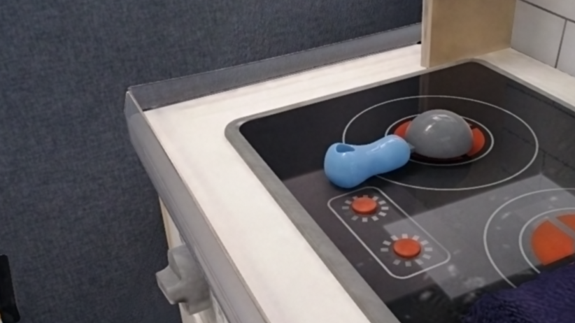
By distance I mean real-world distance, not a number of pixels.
I want to know how far the point at (x=107, y=286) is from the point at (x=309, y=94). 31.7 cm
I want to know how far the point at (x=487, y=249) is from the point at (x=108, y=69). 37.6 cm
I want to know how far the point at (x=459, y=24) is from the point at (x=499, y=89). 6.3 cm
Which one's further back, the point at (x=107, y=286) or the point at (x=309, y=94)? The point at (x=107, y=286)
Would you say the point at (x=459, y=24) lies more than 35 cm from where the camera is? (Y/N) Y
